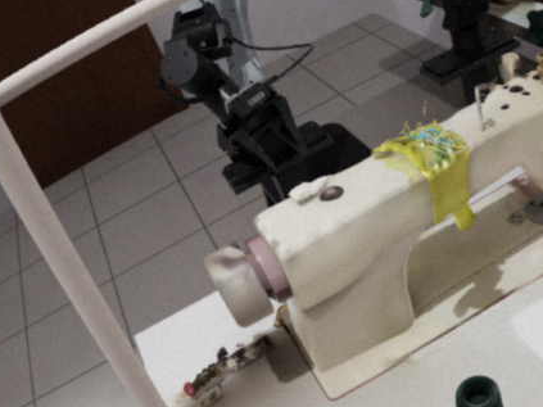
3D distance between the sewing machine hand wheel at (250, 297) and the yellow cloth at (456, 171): 0.28 meters.
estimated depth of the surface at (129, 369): 0.37 meters.
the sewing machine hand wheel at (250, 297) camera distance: 0.71 meters.
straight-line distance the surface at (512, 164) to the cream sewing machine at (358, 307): 0.26 meters.
